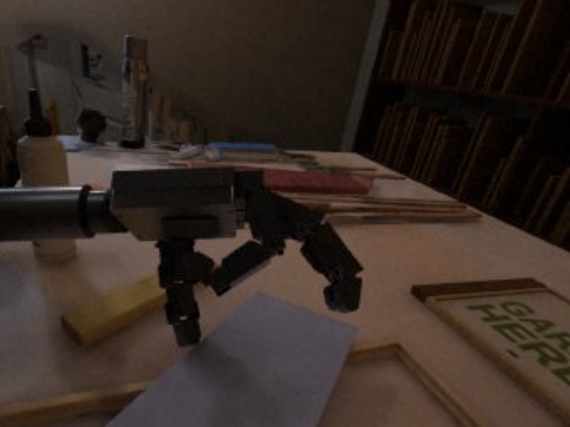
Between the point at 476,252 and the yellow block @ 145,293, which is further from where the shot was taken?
The point at 476,252 is more distant.
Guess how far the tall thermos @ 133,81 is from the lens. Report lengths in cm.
It's 104.0 centimetres away.
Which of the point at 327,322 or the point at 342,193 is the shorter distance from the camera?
The closer one is the point at 327,322.
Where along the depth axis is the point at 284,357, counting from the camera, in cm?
I'd say 37.5 centimetres.
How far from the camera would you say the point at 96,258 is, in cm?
The point at 96,258 sits about 53.6 centimetres away.
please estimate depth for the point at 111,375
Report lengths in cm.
34.8 centimetres, roughly.
